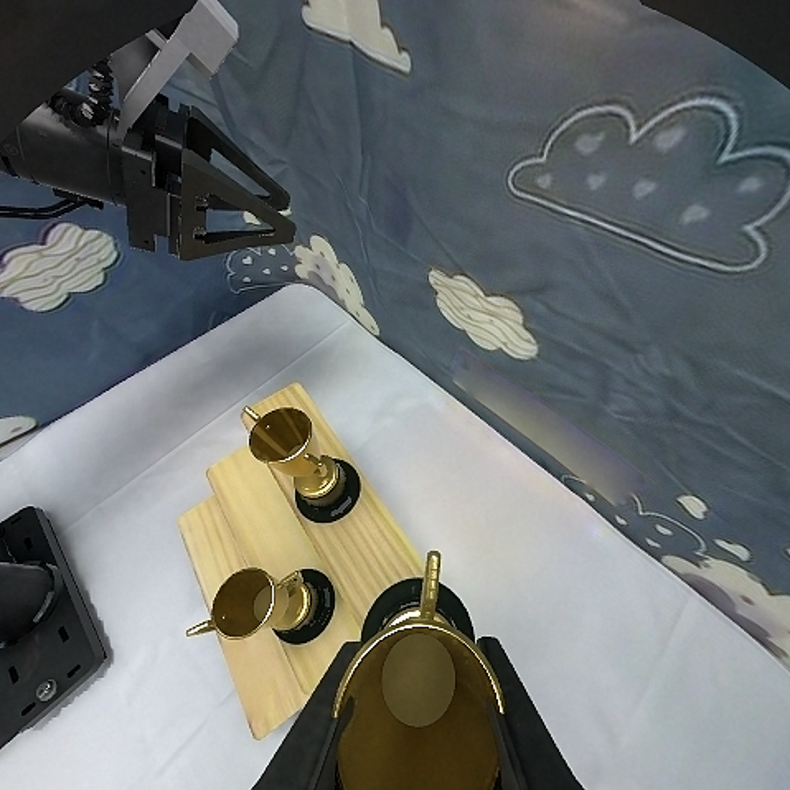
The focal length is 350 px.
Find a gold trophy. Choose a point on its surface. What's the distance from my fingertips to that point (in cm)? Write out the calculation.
Where the fingertips would meet: at (420, 655), depth ≈ 8.7 cm
Gold trophy: at (408, 686), depth ≈ 9.6 cm
Forward = object depth - fingertip depth = 9.6 - 8.7 = 0.9 cm
Right of the fingertips ≈ -0.4 cm
Down from the fingertips ≈ 1.5 cm
Total distance = sqrt(forward^2 + right^2 + down^2) = sqrt(0.9^2 + (-0.4)^2 + 1.5^2) = 1.8 cm
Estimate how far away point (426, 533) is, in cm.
37.7
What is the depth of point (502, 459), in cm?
42.0
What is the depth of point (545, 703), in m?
0.301
